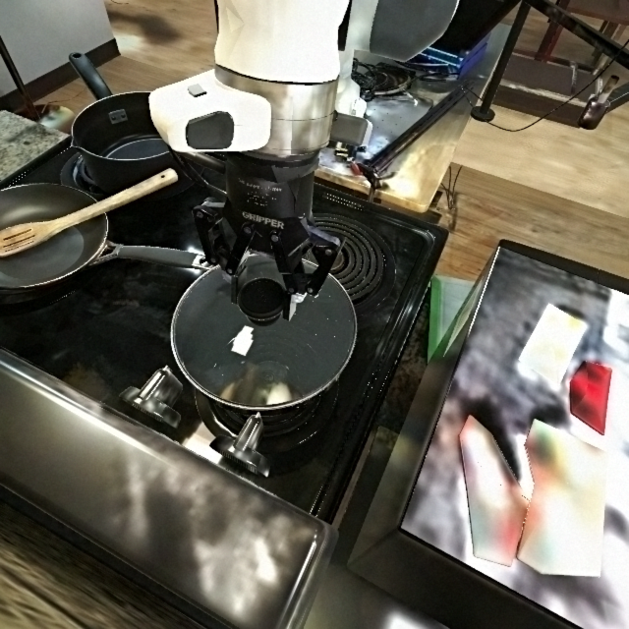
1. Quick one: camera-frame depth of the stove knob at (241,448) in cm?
27.0 cm.
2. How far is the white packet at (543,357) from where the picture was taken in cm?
34.6 cm, roughly.
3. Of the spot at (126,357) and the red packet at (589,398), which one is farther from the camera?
The spot at (126,357), I'd say.
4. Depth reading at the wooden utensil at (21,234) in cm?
It's 65.6 cm away.
